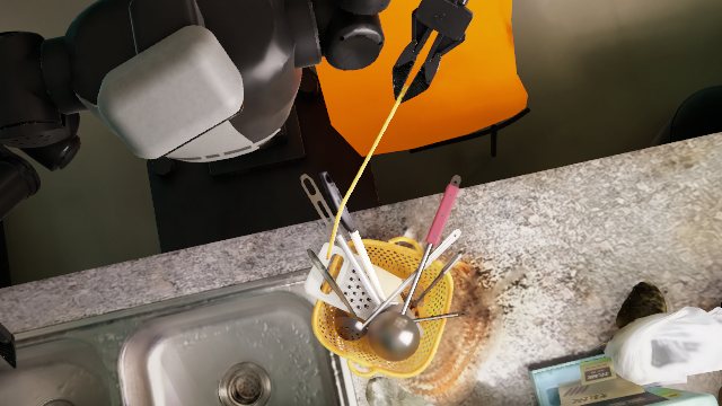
How far off is the long silver metal utensil at (341, 238) from whoever took this picture? Roughly is fine. -> 1.4 meters
Give an estimate of the distance between the yellow basket at (389, 371) and the grater at (352, 279). Roughly is fine. -> 0.2 meters
camera to the pink handled steel ladle at (385, 331) distance pls
Roughly is fine. -> 1.4 meters
Along the viewing direction, how far away is the long thin utensil at (318, 264)? Roughly is fine. -> 1.4 meters
quick q: the small silver slotted ladle at (357, 325) under 3 meters from the cam? (Y/N) -> Y
3.3 meters: is the spot at (209, 211) farther than that from the camera? (Y/N) -> N
How far away does the spot at (199, 232) sit from the point where this was shot? Roughly is fine. -> 2.1 meters
